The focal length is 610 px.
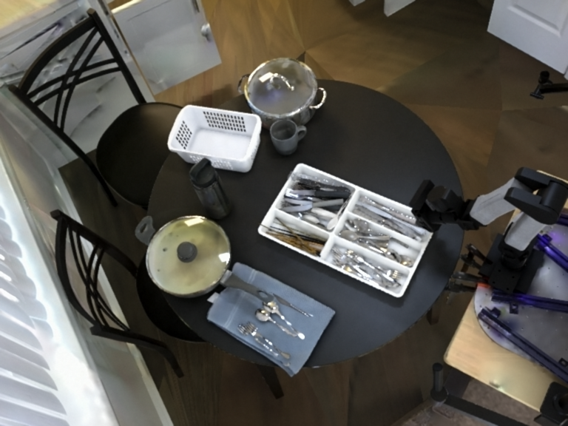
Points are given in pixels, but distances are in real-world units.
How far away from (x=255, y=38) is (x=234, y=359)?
1.778m

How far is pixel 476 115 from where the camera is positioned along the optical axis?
9.759ft

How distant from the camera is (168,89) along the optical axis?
328.9 cm

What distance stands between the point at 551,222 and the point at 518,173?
0.439ft

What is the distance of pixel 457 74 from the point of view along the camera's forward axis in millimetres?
3097

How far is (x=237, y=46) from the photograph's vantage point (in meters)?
3.362

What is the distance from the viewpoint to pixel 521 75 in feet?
9.990

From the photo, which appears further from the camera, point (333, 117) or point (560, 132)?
point (560, 132)

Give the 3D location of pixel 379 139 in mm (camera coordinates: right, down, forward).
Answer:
(328, -254, 2105)

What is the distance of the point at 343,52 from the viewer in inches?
128.00

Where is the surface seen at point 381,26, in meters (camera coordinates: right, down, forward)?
(0.527, -1.011, 3.301)

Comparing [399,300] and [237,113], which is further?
[237,113]

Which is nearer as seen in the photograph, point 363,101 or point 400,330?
point 400,330

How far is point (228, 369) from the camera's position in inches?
101.01

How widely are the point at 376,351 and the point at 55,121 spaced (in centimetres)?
160.5

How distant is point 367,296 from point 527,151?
4.701 feet

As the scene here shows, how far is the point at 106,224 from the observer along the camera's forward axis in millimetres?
2958
